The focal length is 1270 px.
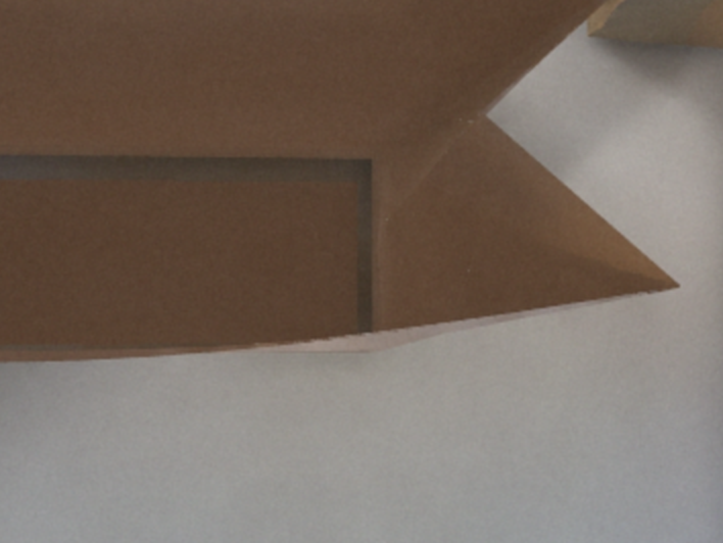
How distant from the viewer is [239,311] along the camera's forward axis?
45.1 cm

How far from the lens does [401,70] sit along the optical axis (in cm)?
29.9

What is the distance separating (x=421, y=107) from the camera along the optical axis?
1.135ft

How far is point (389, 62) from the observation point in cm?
29.1

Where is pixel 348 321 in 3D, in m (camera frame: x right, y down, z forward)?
(-0.005, 0.018, 0.457)

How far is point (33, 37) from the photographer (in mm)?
269

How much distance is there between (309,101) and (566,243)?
0.436 feet

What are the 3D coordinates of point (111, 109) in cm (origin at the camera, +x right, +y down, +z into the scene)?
(-7.0, -4.6, 35.2)

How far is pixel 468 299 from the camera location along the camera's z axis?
0.31 meters

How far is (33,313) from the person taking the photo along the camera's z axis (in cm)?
43.8

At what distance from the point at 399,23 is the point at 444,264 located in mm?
75

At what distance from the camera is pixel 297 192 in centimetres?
45.7
